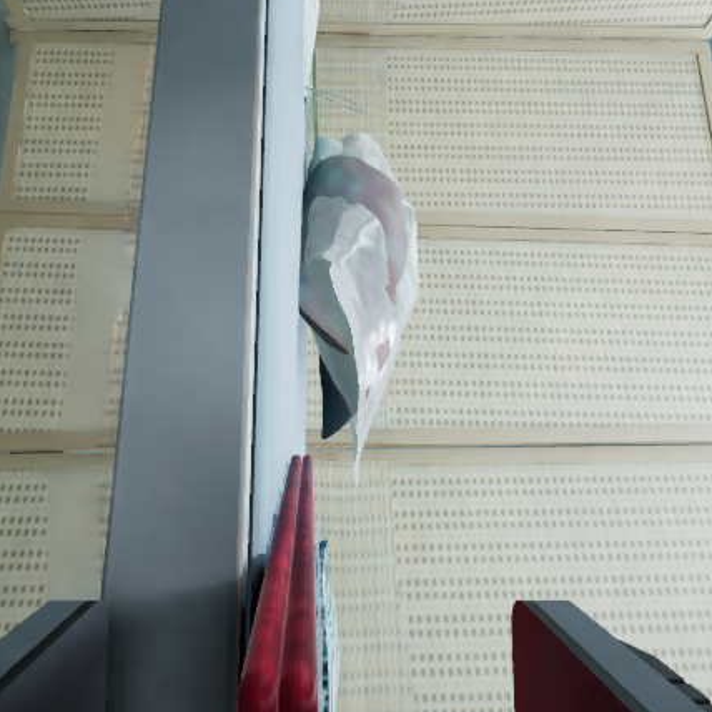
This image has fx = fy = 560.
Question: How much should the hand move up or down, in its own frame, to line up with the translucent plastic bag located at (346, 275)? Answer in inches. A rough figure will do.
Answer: 4 in up

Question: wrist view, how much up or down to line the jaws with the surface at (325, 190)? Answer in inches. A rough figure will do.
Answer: 8 in up

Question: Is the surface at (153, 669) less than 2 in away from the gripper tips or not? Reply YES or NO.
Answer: YES

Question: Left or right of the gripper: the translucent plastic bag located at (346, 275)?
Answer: Right

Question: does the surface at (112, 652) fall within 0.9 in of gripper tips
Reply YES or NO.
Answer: NO

